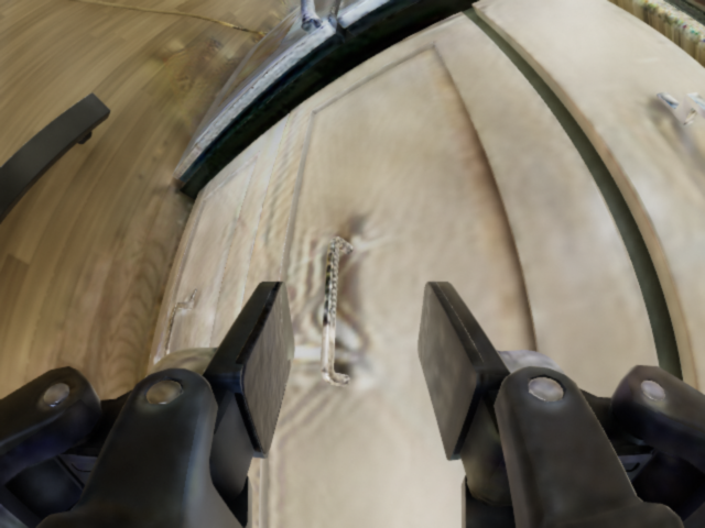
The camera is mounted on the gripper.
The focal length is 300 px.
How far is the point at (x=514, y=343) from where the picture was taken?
5 inches from the camera.
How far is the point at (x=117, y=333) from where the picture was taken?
19 inches from the camera.
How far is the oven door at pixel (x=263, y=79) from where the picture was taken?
17 inches from the camera.
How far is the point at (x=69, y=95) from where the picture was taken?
17 inches from the camera.
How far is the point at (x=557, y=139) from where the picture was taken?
6 inches from the camera.
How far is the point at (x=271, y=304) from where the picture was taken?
2 inches from the camera.
